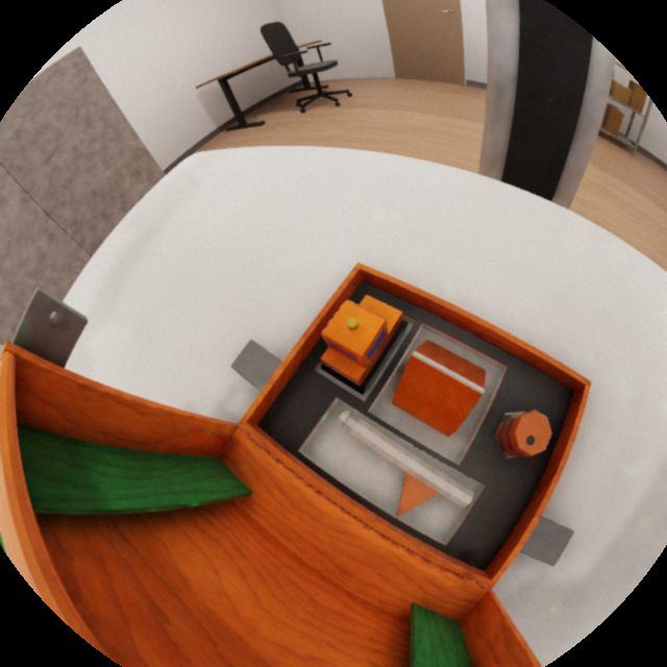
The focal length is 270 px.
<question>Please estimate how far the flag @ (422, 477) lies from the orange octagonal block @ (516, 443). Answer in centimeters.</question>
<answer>The vector from the flag @ (422, 477) to the orange octagonal block @ (516, 443) has a length of 3.6 centimetres.</answer>
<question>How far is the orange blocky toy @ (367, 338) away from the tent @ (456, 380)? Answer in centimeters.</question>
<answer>The vector from the orange blocky toy @ (367, 338) to the tent @ (456, 380) has a length of 3.4 centimetres.</answer>
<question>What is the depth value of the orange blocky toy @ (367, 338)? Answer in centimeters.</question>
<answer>The orange blocky toy @ (367, 338) has a depth from the camera of 9.2 centimetres.</answer>
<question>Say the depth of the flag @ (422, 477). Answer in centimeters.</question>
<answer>The z-distance from the camera to the flag @ (422, 477) is 8.6 centimetres.</answer>
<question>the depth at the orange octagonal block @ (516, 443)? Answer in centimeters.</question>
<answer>Along the camera's viewing axis, the orange octagonal block @ (516, 443) is 7.1 centimetres out.</answer>
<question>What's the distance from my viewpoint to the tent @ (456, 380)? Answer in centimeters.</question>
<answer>The image puts the tent @ (456, 380) at a depth of 8.2 centimetres.</answer>
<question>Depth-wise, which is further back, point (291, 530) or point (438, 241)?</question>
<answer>Of point (291, 530) and point (438, 241), the camera is farther from point (438, 241).</answer>
